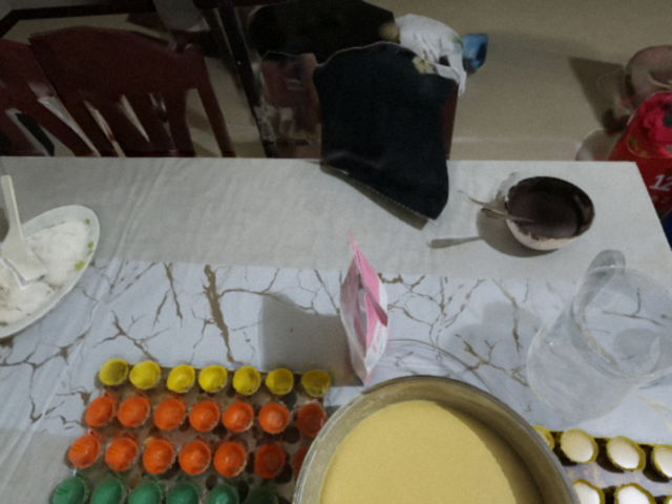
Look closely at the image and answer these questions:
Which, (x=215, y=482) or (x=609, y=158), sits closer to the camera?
(x=215, y=482)

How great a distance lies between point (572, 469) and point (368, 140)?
672 millimetres

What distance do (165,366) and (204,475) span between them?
0.572 feet

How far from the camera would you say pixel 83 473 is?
579 millimetres

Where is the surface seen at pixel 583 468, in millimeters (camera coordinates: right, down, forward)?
(307, 269, 518)

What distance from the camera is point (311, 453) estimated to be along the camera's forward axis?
1.411 feet

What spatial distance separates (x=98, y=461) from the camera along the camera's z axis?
1.920 feet

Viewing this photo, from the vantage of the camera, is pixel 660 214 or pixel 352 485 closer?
pixel 352 485

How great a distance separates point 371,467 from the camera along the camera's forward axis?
47.1 cm

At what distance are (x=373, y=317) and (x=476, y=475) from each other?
0.666ft

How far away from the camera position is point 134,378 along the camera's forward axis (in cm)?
63.1

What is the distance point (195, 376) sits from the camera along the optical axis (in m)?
0.627

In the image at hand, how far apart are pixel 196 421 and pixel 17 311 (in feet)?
1.320

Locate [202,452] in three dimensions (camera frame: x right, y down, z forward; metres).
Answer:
(-0.184, 0.275, 0.575)

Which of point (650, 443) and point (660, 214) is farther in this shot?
point (660, 214)

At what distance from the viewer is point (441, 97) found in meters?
0.864

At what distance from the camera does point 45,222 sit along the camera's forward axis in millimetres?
855
